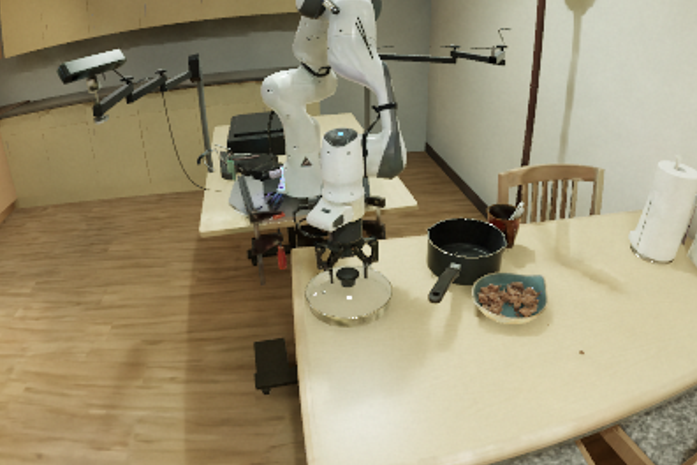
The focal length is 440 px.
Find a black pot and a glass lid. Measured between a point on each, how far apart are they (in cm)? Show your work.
Black pot: at (460, 250), depth ≈ 123.0 cm
Glass lid: at (354, 298), depth ≈ 95.5 cm
Gap across the image ≈ 27.9 cm
Depth gap = 123.0 − 95.5 = 27.5 cm
Total distance = √(gap across the image² + depth gap²) = √(27.9² + 27.5²) = 39.2 cm
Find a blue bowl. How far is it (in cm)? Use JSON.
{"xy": [493, 279], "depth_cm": 107.5}
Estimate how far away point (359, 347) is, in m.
0.879
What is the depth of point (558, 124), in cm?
209.4
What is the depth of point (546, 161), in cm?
224.8
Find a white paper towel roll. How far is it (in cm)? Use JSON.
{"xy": [666, 178], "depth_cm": 109.2}
